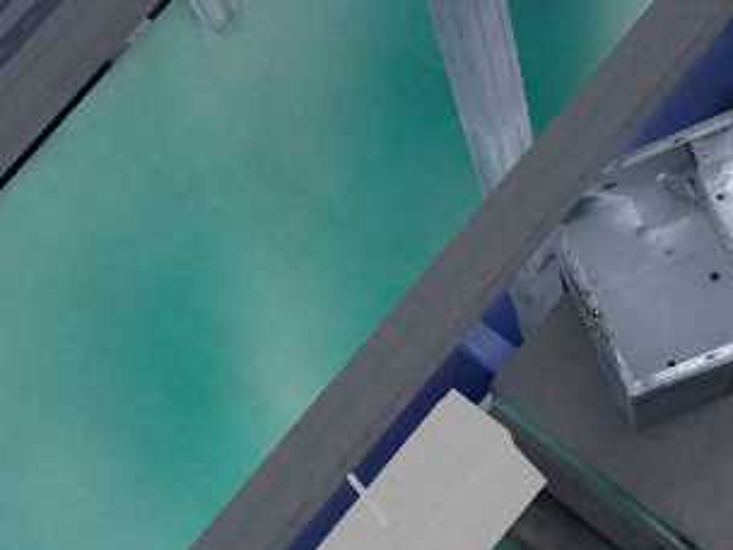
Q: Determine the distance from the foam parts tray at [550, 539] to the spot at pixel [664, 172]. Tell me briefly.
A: It comes to 0.59 meters.
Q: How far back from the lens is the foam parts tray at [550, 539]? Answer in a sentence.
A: The camera is 2.31 meters from the foam parts tray at [550, 539].
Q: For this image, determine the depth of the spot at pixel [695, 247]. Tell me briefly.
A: Close to 2.42 meters.
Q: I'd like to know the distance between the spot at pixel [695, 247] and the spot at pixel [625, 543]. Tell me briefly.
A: The distance is about 0.47 meters.
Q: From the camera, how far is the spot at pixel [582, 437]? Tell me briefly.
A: Looks like 2.35 meters.
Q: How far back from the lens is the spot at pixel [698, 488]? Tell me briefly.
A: Close to 2.29 meters.
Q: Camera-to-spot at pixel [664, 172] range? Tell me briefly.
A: Depth: 2.43 meters.
